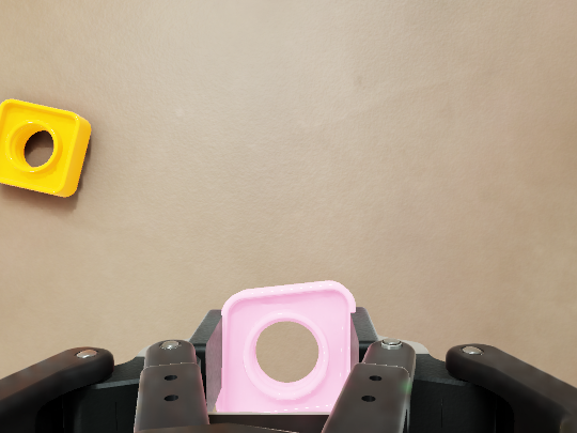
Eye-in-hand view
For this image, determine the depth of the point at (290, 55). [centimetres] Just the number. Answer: 28.0
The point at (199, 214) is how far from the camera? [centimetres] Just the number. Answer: 27.5
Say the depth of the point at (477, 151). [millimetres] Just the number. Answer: 270
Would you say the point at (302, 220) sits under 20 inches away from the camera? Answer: yep
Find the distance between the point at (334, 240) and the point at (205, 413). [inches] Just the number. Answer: 7.5
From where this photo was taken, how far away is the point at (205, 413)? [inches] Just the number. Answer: 3.4
